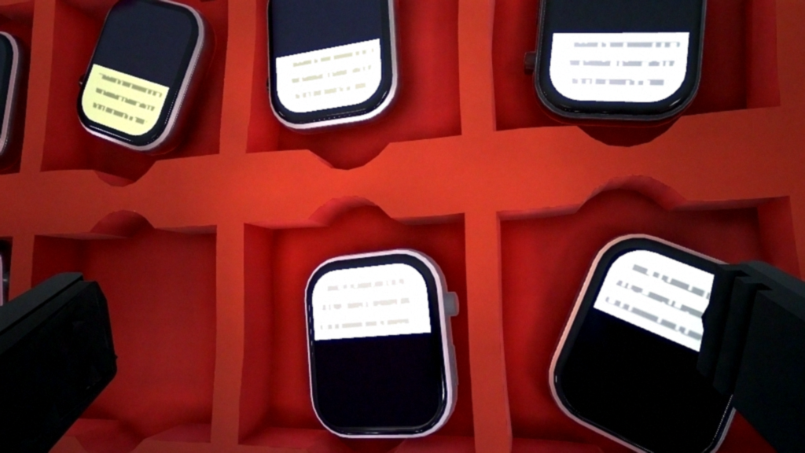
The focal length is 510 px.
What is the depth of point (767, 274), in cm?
6.5
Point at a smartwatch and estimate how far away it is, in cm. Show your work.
Pixel: (406, 366)
Edges: (382, 251), (382, 438)
Apparent size = 438 − 251 = 187 px
Actual size ≈ 5.0 cm
Depth = focal length × actual size / apparent size = 510 × 5.0 / 187 = 13.6 cm
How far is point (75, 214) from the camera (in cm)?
16.0
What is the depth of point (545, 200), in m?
0.128
